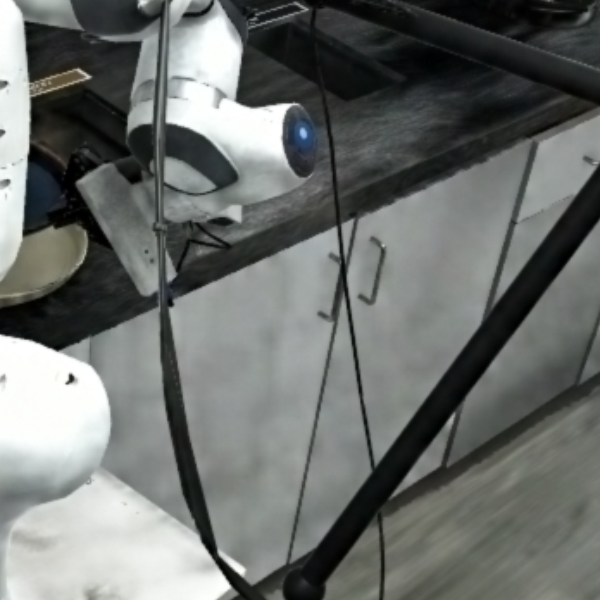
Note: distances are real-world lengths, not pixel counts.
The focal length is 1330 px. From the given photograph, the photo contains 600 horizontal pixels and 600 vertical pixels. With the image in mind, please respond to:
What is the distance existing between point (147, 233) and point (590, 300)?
4.778 ft

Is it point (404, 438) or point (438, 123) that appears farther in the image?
point (438, 123)

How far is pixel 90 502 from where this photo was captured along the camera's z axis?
4.653 feet

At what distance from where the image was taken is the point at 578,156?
7.244ft

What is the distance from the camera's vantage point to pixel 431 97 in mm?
2036

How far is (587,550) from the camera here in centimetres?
252.3

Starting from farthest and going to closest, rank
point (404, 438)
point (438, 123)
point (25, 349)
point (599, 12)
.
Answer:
point (599, 12) → point (438, 123) → point (404, 438) → point (25, 349)

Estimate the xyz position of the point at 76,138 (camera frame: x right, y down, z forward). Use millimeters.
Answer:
(-332, -240, 1970)

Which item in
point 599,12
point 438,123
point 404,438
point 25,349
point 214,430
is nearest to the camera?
point 25,349

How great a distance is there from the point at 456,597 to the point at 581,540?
314mm

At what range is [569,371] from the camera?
2.701 m

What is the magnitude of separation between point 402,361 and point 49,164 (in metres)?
0.805

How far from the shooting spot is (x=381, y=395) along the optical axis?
2.166 meters

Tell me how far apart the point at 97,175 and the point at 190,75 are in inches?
5.82

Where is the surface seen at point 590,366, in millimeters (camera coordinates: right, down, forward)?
(596, 137, 2747)

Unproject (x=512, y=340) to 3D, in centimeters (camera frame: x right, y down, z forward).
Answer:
(38.4, 7.3, 240.9)

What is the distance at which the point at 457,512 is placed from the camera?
100.58 inches

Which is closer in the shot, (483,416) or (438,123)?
(438,123)

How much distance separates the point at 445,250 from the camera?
6.778 ft

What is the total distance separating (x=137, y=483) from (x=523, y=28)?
106.0 centimetres

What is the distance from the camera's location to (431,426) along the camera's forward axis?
1.072 meters

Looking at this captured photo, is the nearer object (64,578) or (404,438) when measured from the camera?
(404,438)

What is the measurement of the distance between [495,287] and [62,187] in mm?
1019
